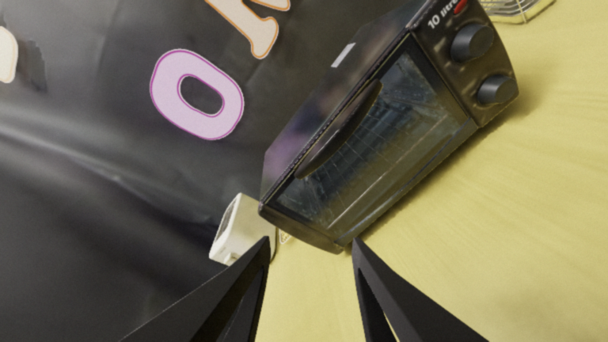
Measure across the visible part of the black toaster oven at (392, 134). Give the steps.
Real span ~ 26.1 cm
Edges: (331, 65), (427, 174)
Span in pixels = sqrt((427 - 331)**2 + (174 - 65)**2) = 145 px
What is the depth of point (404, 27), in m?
0.212
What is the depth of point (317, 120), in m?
0.280
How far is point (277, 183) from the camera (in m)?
0.277
